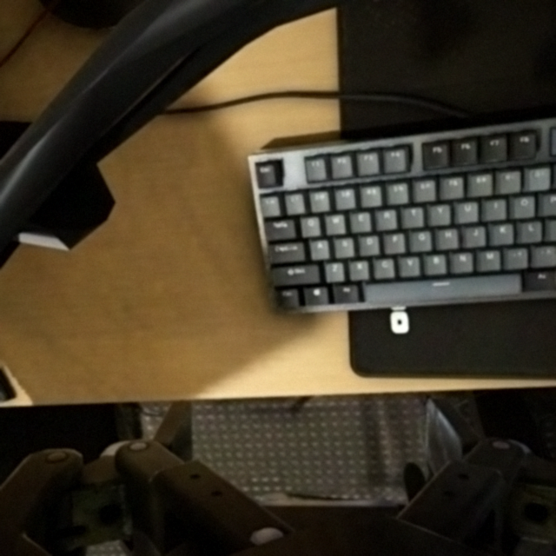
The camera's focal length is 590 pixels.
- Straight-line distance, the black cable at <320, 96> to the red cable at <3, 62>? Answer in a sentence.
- It's about 25.7 centimetres.
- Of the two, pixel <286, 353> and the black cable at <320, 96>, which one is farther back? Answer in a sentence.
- I think pixel <286, 353>.
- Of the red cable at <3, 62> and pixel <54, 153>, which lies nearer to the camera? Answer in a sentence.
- It's pixel <54, 153>.
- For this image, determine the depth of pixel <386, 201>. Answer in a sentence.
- Pixel <386, 201> sits about 44.7 centimetres away.
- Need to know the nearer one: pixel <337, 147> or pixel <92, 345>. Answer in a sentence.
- I'd say pixel <337, 147>.
